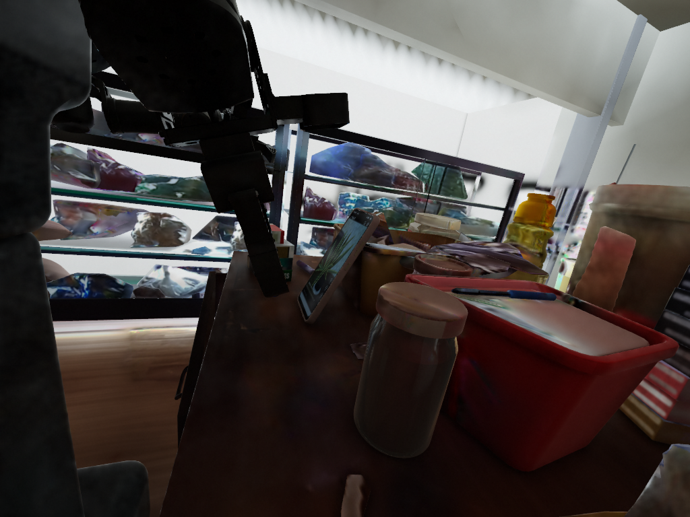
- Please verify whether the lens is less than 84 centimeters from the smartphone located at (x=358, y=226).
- Yes
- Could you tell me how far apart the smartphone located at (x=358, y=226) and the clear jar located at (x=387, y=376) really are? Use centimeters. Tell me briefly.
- Looks like 22.0 centimeters.
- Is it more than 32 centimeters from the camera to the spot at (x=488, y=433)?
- No
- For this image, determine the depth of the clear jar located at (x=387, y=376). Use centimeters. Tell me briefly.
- It's about 18.2 centimeters away.
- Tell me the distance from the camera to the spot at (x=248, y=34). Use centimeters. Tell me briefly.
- 23.1 centimeters.
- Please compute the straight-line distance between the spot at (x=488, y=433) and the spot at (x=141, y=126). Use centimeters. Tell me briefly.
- Somewhere around 91.9 centimeters.
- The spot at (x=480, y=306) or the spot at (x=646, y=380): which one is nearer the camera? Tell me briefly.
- The spot at (x=480, y=306), by the look of it.
